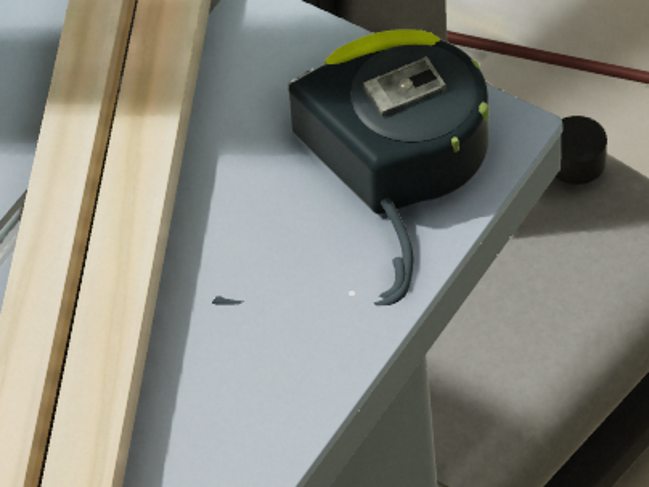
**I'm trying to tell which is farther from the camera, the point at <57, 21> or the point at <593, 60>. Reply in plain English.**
My answer is the point at <593, 60>.

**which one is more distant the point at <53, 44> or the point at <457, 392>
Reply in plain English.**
The point at <457, 392> is more distant.

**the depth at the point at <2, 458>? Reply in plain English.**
Looks like 1.37 m.

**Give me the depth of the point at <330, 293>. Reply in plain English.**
The camera is 1.44 m from the point at <330, 293>.

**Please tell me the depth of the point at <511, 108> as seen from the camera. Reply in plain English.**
About 1.49 m.

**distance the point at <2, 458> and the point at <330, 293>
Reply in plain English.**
Around 0.16 m.

